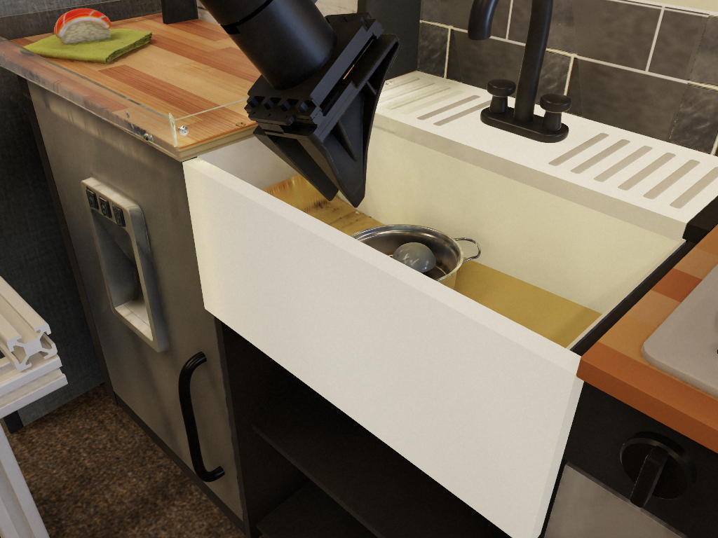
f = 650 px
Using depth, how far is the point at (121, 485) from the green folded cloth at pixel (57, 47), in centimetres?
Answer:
55.0 cm
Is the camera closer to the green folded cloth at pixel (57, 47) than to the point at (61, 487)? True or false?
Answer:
true
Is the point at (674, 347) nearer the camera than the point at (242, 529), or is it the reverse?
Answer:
the point at (674, 347)
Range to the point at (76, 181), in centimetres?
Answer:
71.6 cm
